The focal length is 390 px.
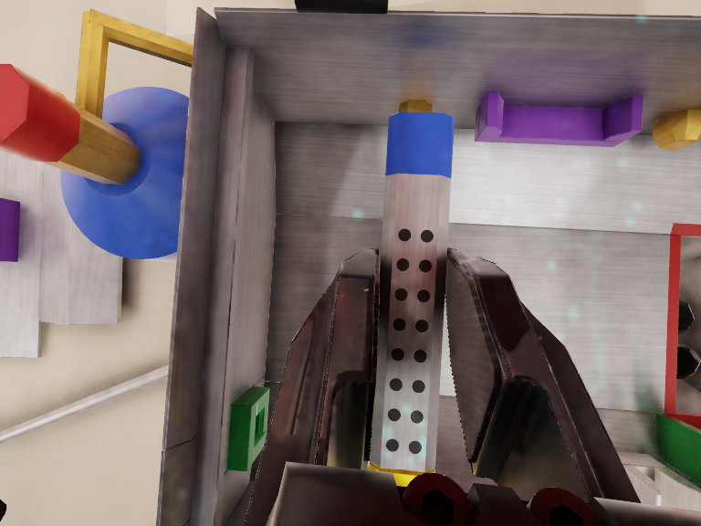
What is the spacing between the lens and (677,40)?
8.5cm

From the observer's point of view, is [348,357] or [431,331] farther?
[431,331]

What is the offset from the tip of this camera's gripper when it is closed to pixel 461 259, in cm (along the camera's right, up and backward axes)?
(1.0, -0.2, 1.4)

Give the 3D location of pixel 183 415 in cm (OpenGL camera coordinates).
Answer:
(-3.8, -3.4, -8.8)

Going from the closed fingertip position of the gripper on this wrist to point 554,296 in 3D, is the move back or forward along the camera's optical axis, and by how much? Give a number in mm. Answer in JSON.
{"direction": "forward", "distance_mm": 35}

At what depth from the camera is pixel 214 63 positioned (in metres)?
0.09

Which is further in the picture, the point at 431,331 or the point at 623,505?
the point at 431,331

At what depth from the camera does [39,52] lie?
202 millimetres

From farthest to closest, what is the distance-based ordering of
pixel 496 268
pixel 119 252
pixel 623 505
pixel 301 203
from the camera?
pixel 301 203 → pixel 119 252 → pixel 496 268 → pixel 623 505

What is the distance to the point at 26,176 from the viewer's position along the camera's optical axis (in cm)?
19.6

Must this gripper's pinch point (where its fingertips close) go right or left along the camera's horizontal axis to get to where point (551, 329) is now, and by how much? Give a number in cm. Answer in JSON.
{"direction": "right", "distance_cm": 5.6}

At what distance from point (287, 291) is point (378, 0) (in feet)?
0.33

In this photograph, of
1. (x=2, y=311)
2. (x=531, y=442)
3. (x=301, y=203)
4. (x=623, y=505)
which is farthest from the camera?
(x=2, y=311)

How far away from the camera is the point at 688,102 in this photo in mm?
110

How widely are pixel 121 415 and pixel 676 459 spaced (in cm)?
22.8

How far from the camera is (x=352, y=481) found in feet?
0.10

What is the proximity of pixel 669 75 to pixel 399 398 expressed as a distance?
0.341 feet

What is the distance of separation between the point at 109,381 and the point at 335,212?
5.63 inches

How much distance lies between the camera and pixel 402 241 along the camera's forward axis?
0.10 meters

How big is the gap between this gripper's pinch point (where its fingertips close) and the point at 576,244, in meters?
0.07

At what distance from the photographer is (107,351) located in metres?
0.19

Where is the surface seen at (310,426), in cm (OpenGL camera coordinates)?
(-0.6, -2.5, -5.9)

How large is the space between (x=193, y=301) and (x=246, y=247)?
0.111 feet

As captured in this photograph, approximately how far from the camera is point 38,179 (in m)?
0.20

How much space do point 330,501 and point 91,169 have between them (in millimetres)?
106

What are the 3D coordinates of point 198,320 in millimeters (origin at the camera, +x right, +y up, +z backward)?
(-35, -13, -91)

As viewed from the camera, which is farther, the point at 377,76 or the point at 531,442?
the point at 377,76
